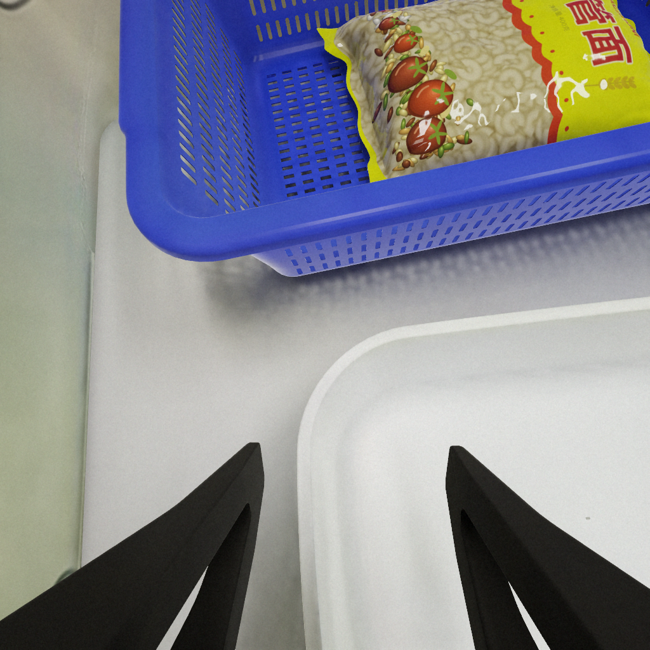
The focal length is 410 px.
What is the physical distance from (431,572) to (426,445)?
0.183 feet

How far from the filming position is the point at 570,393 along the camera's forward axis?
8.10 inches

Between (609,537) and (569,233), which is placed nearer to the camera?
(609,537)

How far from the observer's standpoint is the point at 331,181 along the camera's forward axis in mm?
268

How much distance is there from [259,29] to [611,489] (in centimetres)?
36.9

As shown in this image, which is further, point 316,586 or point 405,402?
point 405,402

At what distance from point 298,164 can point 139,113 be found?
0.125 m

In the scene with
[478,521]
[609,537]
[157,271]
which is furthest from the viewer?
[157,271]

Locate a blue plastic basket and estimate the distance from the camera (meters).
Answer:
(469, 211), 0.188 meters

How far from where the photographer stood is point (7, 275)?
0.201 metres

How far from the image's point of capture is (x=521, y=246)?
0.243 m

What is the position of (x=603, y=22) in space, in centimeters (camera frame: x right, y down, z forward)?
(16.3, -17.7, 23.8)

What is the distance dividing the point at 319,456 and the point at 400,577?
0.239 feet

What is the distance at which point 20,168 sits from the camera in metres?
0.228

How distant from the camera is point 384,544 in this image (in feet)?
0.630

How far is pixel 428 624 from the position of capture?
0.588ft

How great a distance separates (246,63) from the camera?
31.1 cm

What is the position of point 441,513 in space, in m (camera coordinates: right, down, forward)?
(0.056, 0.090, 0.194)
